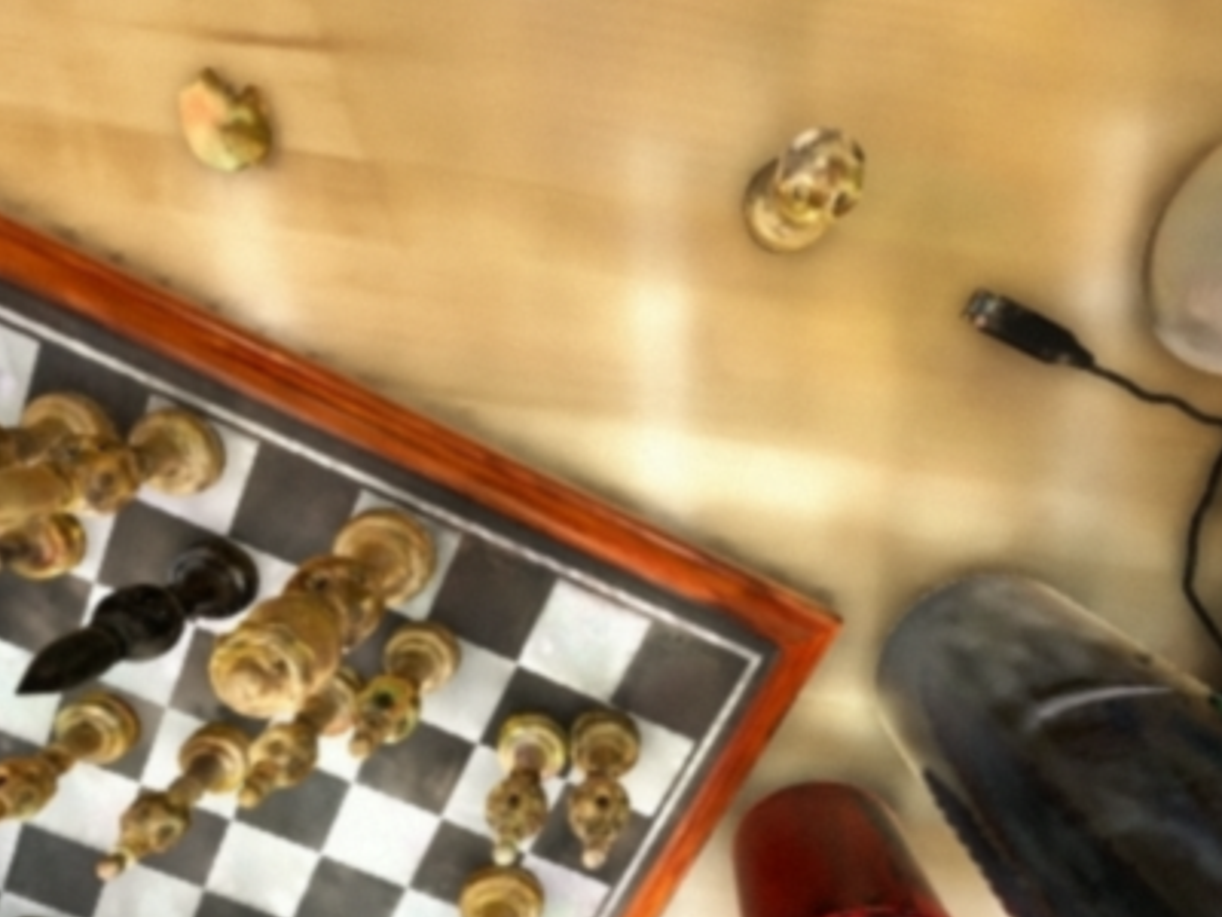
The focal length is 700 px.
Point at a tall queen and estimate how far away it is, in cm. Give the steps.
Location: (337, 609)
Endpoints: (290, 579), (356, 647)
Apparent size = √((356 − 290)² + (647 − 579)²) = 95 px
True size ≈ 2.7 cm
Depth = focal length × true size ÷ apparent size = 700 × 2.7 ÷ 95 = 19.9 cm
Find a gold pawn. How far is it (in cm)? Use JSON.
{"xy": [25, 780], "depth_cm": 23.6}
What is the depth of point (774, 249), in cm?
24.5
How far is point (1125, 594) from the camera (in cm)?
28.7
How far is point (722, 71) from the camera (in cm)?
23.6
